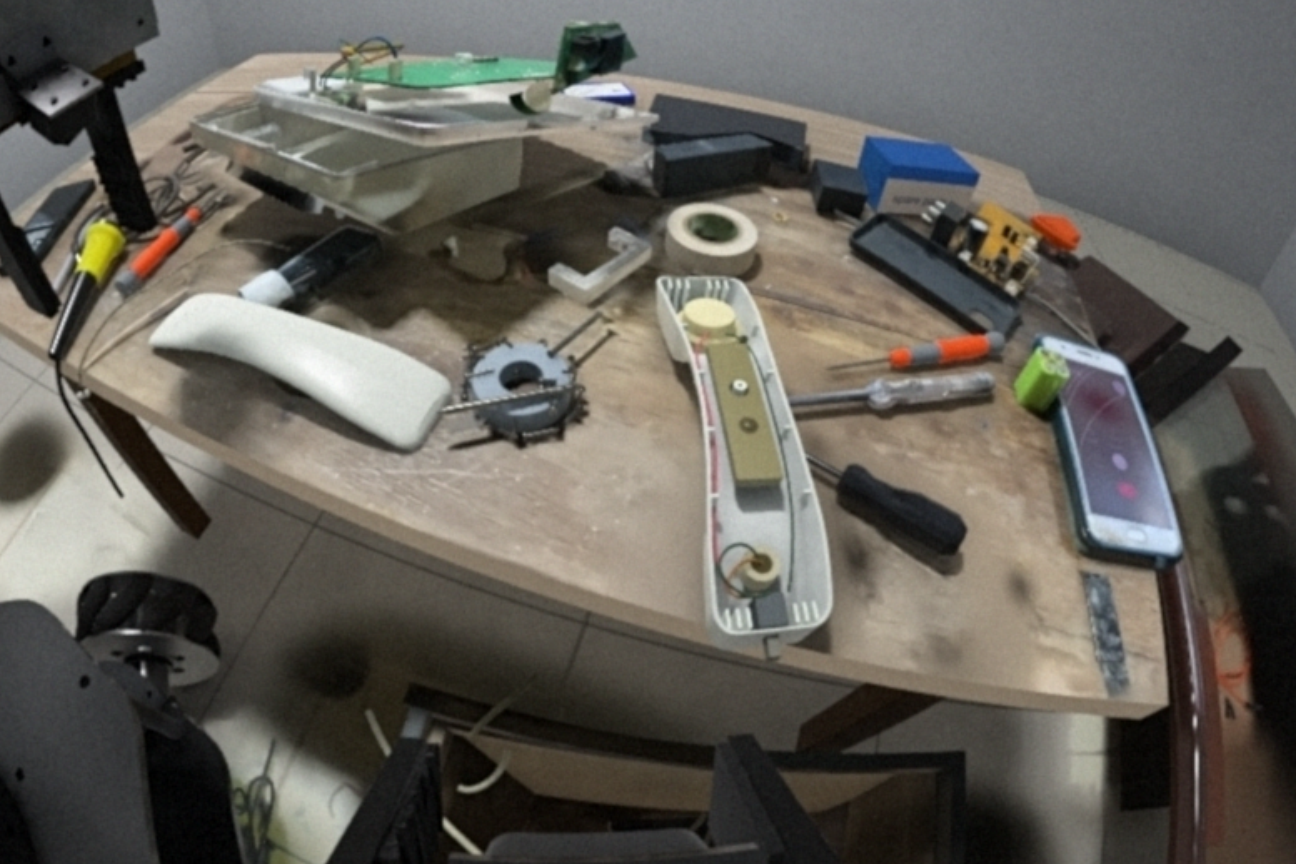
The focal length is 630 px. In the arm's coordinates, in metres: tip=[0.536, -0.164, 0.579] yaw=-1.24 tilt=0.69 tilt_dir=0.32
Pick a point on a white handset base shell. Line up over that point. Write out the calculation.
White handset base shell: pixel (781, 612)
Going straight down, the gripper lands at: (561, 833)
Gap right in the image ~ 0.079 m
Gap up in the image ~ 0.067 m
Image right, in the arm's axes = (cos(yaw), sin(yaw)) = (cos(-1.24), sin(-1.24)) = (0.325, -0.946)
Image up, in the arm's axes = (-sin(yaw), cos(yaw)) = (0.946, 0.325)
Move = gap right * image right + gap up * image up = 0.079 * (0.325, -0.946) + 0.067 * (0.946, 0.325) = (0.089, -0.053) m
Target = tip + move = (0.536, -0.164) + (0.089, -0.053) = (0.625, -0.217) m
Length of the move = sqrt(0.089**2 + (-0.053)**2) = 0.104 m
Already lined up (within 0.02 m)? 0.104 >= 0.02, so no
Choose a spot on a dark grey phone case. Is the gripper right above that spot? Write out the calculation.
Dark grey phone case: pixel (961, 297)
Going straight down, the gripper lands at: (561, 833)
Gap right in the image ~ 0.280 m
Gap up in the image ~ 0.281 m
Image right, in the arm's axes = (cos(yaw), sin(yaw)) = (cos(-1.24), sin(-1.24)) = (0.325, -0.946)
Image up, in the arm's axes = (-sin(yaw), cos(yaw)) = (0.946, 0.325)
Move = gap right * image right + gap up * image up = 0.280 * (0.325, -0.946) + 0.281 * (0.946, 0.325) = (0.357, -0.174) m
Target = tip + move = (0.536, -0.164) + (0.357, -0.174) = (0.893, -0.338) m
Length of the move = sqrt(0.357**2 + (-0.174)**2) = 0.397 m
Lined up (within 0.02 m)? 0.397 >= 0.02, so no
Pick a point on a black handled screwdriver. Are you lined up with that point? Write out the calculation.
Black handled screwdriver: pixel (924, 524)
Going straight down, the gripper lands at: (561, 833)
Gap right in the image ~ 0.158 m
Gap up in the image ~ 0.101 m
Image right, in the arm's axes = (cos(yaw), sin(yaw)) = (cos(-1.24), sin(-1.24)) = (0.325, -0.946)
Image up, in the arm's axes = (-sin(yaw), cos(yaw)) = (0.946, 0.325)
Move = gap right * image right + gap up * image up = 0.158 * (0.325, -0.946) + 0.101 * (0.946, 0.325) = (0.147, -0.117) m
Target = tip + move = (0.536, -0.164) + (0.147, -0.117) = (0.683, -0.281) m
Length of the move = sqrt(0.147**2 + (-0.117)**2) = 0.188 m
Lined up (within 0.02 m)? 0.188 >= 0.02, so no
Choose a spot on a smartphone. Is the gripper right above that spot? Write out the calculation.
Smartphone: pixel (1126, 532)
Going straight down, the gripper lands at: (561, 833)
Gap right in the image ~ 0.300 m
Gap up in the image ~ 0.080 m
Image right, in the arm's axes = (cos(yaw), sin(yaw)) = (cos(-1.24), sin(-1.24)) = (0.325, -0.946)
Image up, in the arm's axes = (-sin(yaw), cos(yaw)) = (0.946, 0.325)
Move = gap right * image right + gap up * image up = 0.300 * (0.325, -0.946) + 0.080 * (0.946, 0.325) = (0.173, -0.258) m
Target = tip + move = (0.536, -0.164) + (0.173, -0.258) = (0.709, -0.422) m
Length of the move = sqrt(0.173**2 + (-0.258)**2) = 0.311 m
Lined up (within 0.02 m)? 0.311 >= 0.02, so no
